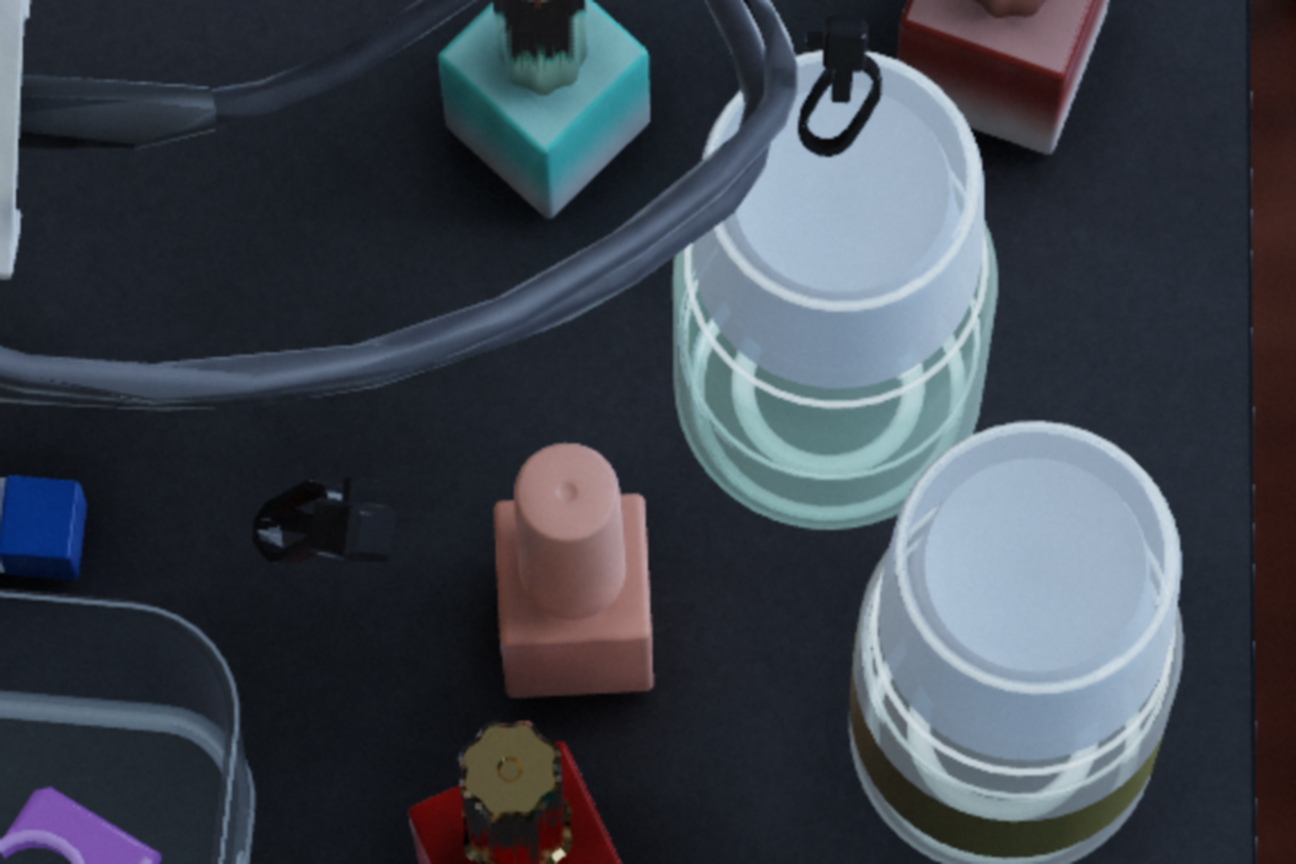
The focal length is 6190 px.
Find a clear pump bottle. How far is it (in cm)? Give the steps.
Location: (1040, 728)
Endpoints: (861, 604), (1175, 693)
Size in pixels = sqrt((1175 - 861)**2 + (693 - 604)**2) = 326 px
Actual size ~ 5.3 cm
Distance from the camera = focal length * actual size / size in pixels = 6190 * 5.3 / 326 = 100.6 cm
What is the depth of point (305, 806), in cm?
107.0
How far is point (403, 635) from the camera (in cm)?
107.8
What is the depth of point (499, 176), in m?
1.10
